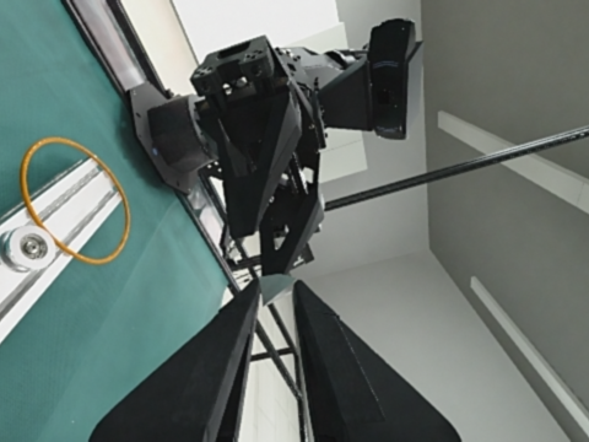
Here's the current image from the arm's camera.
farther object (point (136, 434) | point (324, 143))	Point (324, 143)
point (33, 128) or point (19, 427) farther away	Point (33, 128)
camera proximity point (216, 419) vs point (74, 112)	Point (216, 419)
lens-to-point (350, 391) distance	7 cm
